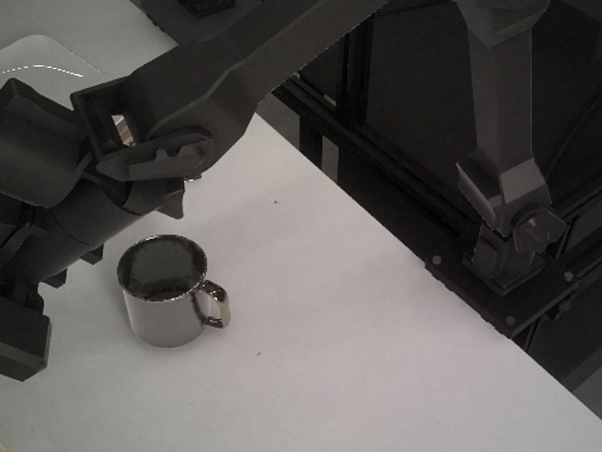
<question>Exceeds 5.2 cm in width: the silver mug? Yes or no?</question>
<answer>Yes</answer>
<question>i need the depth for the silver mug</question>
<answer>74.2 cm</answer>
